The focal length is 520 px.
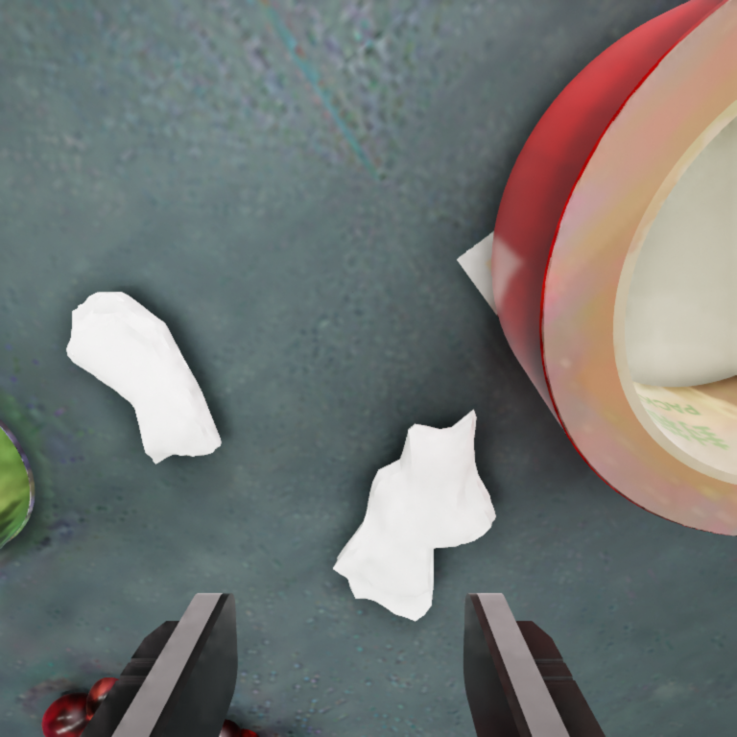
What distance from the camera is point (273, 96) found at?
0.120 metres

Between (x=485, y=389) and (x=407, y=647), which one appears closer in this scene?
(x=485, y=389)

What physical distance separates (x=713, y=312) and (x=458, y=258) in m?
0.069

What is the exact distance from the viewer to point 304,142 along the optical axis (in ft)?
0.407

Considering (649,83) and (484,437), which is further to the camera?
(484,437)

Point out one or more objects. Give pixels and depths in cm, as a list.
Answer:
- red tape roll (555,307): 9.0 cm

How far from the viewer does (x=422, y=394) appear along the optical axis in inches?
5.89

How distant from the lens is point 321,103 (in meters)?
0.121

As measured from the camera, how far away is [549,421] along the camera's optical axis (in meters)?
0.152

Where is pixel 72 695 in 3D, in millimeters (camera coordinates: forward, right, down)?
(200, -114, 125)

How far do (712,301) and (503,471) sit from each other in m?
0.073

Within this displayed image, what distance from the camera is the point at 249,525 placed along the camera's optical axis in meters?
0.169

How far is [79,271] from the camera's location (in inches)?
5.41

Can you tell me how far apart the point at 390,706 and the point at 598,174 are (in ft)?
0.671

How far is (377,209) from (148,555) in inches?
5.34

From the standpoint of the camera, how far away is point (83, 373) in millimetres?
149

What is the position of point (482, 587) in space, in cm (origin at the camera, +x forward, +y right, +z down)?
(17.8, 3.9, 7.5)

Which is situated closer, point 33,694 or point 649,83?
point 649,83
